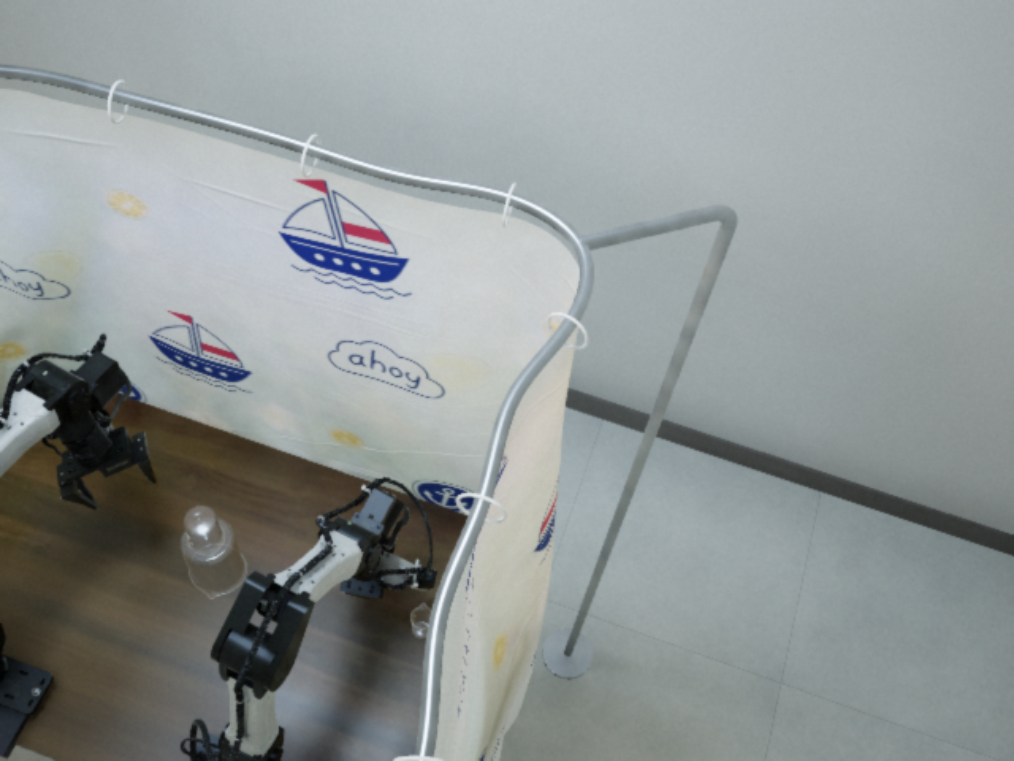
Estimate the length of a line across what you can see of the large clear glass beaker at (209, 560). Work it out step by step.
Physical size: about 8.4 cm
Edges: (188, 568), (239, 549)
Size in the image = sqrt((239 - 188)^2 + (568 - 549)^2) = 54 px
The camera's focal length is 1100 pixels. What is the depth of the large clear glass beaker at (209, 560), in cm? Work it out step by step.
Depth = focal length * physical size / size in the image = 1100 * 8.4 / 54 = 171.1 cm
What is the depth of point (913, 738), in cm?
256.7
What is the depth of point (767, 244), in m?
2.245
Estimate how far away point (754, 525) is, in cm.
282.9
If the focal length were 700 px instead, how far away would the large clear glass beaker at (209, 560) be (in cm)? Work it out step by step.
Depth = focal length * physical size / size in the image = 700 * 8.4 / 54 = 108.9 cm
